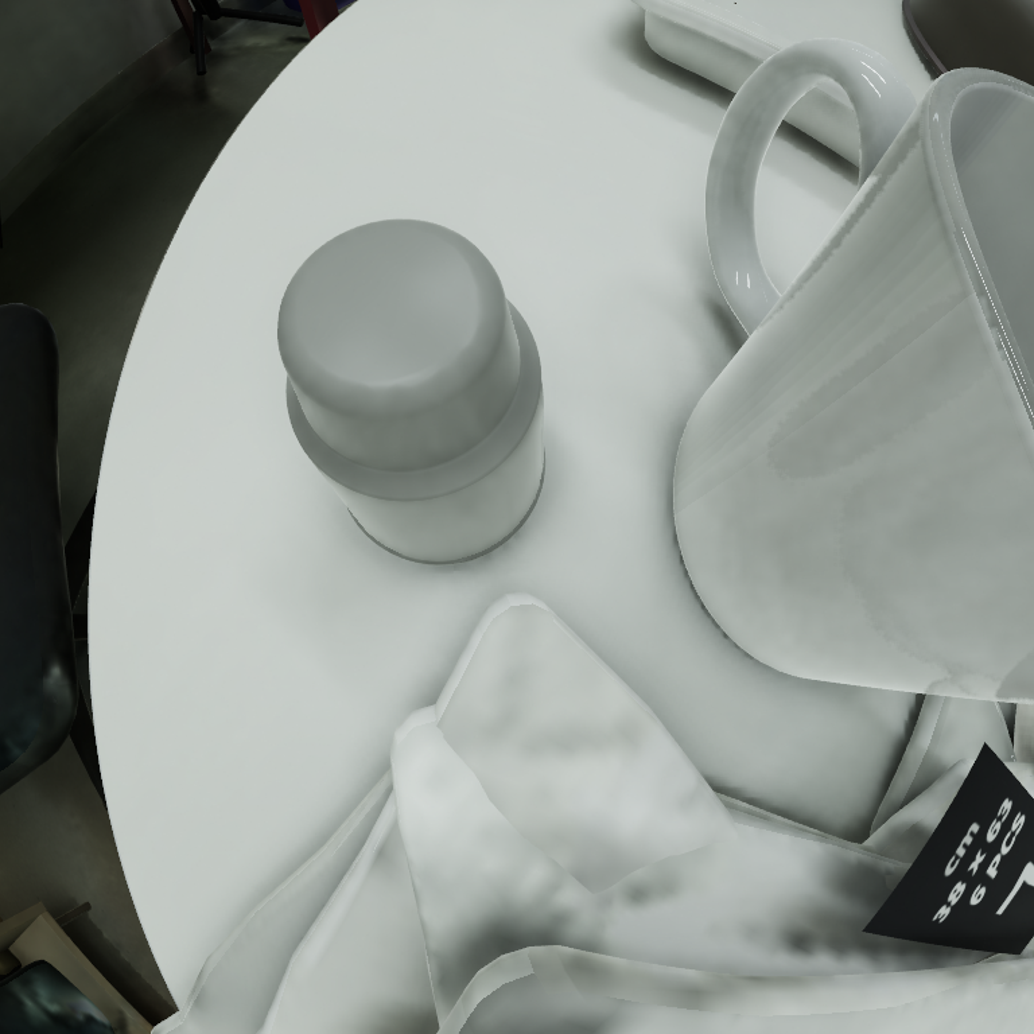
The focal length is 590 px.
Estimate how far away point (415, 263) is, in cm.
6.5
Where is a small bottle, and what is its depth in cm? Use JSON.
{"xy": [370, 383], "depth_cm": 6.3}
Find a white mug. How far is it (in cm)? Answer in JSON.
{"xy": [971, 248], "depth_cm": 3.0}
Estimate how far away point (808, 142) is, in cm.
14.4
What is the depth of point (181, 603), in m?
0.134
